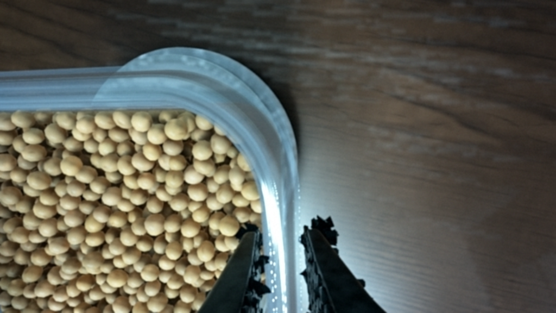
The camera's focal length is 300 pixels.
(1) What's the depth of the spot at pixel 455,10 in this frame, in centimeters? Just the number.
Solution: 17.1
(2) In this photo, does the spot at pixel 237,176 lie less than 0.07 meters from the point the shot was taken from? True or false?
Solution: False.
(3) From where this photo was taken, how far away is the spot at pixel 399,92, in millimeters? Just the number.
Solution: 189
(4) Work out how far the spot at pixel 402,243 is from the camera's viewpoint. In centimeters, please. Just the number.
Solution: 21.7
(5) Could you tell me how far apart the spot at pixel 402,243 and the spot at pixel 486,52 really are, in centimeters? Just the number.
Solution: 13.5
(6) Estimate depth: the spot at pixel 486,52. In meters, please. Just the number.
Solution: 0.174
